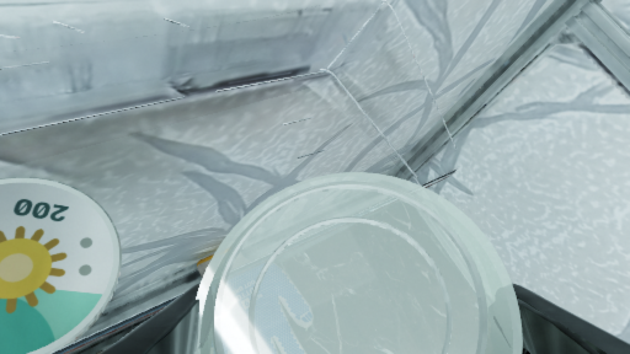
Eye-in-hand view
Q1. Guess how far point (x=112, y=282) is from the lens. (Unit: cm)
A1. It's about 18.1 centimeters away.

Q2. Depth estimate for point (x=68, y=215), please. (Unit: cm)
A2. I'd estimate 18.4 centimeters.

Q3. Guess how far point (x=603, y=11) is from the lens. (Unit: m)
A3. The depth is 0.414 meters.

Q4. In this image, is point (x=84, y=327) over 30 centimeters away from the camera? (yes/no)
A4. no

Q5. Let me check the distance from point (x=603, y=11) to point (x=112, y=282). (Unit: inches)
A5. roughly 20.1 inches

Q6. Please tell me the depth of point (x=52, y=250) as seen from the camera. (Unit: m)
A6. Approximately 0.176 meters.

